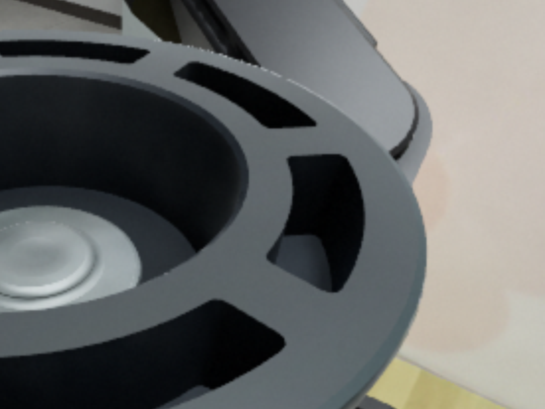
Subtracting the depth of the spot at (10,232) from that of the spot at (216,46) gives 0.218m.
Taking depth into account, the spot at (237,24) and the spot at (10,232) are 0.223m apart.
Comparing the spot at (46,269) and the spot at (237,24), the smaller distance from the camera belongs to the spot at (46,269).
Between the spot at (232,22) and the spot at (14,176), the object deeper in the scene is the spot at (232,22).
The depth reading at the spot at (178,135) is 0.053m.
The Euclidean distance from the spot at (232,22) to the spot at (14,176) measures 0.213m.
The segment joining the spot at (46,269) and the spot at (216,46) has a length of 0.234m.
